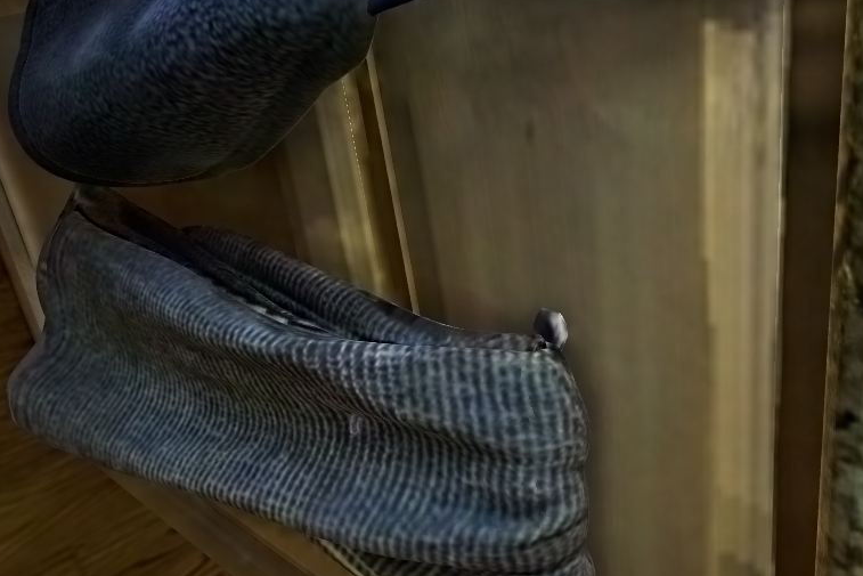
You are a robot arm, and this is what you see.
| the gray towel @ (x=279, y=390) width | 9 cm |
